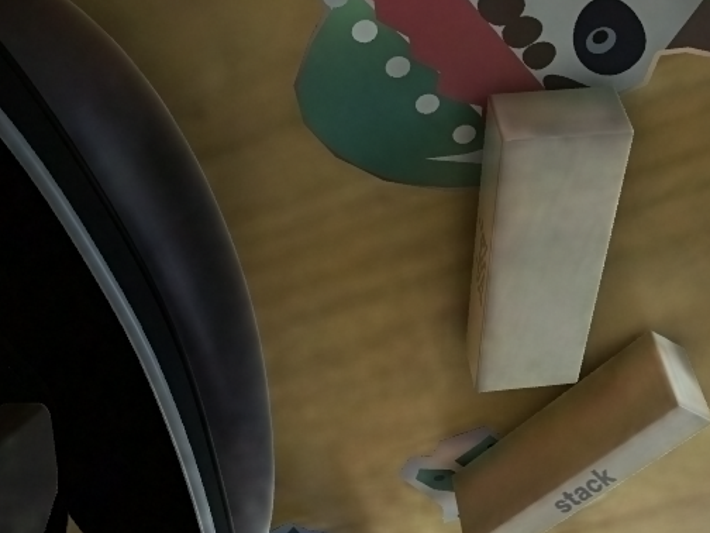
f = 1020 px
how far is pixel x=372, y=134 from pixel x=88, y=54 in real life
6.7 cm.
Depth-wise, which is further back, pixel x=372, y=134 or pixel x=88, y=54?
Pixel x=372, y=134.
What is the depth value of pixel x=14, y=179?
19.5 cm.
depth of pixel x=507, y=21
18.4 cm.
